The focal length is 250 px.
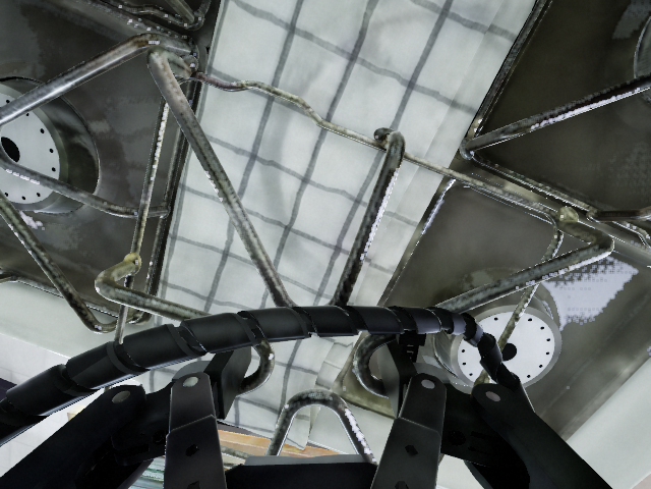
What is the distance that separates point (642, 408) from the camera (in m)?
0.214

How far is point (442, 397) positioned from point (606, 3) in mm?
251

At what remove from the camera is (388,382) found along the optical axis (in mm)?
111

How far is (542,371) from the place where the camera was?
8.16 inches

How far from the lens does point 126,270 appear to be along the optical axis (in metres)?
0.130

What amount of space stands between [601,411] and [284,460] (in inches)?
12.19

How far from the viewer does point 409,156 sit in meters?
0.126

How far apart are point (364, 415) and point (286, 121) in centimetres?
25.4

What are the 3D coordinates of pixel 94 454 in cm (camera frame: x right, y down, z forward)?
(-7.1, 6.4, 7.8)

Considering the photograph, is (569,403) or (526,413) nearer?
(526,413)

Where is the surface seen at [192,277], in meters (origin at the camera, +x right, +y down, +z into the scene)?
(-0.100, 0.025, 0.192)

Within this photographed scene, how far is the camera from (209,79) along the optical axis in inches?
4.74

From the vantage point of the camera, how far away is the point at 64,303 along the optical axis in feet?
0.714

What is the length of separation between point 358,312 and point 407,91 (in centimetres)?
13.8

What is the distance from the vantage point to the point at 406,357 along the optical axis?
0.104 meters

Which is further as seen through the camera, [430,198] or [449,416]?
[430,198]

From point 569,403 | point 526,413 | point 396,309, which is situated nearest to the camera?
point 526,413
